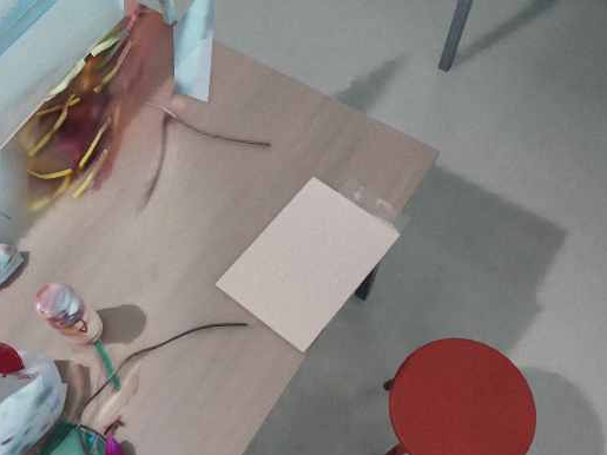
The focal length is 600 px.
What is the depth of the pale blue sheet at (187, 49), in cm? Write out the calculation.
True size ≈ 8.5 cm
Edges: (174, 48), (212, 51)
Apparent size = √((212 − 174)² + (51 − 48)²) = 38 px
Depth = focal length × true size / apparent size = 600 × 8.5 / 38 = 134.2 cm
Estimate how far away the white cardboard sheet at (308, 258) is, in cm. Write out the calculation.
True size ≈ 34.1 cm
Edges: (259, 319), (366, 188)
Apparent size = √((366 − 259)² + (319 − 188)²) = 169 px
Depth = focal length × true size / apparent size = 600 × 34.1 / 169 = 121.1 cm
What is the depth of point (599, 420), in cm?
174.0
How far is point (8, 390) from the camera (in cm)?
106.2
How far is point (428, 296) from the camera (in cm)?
190.4
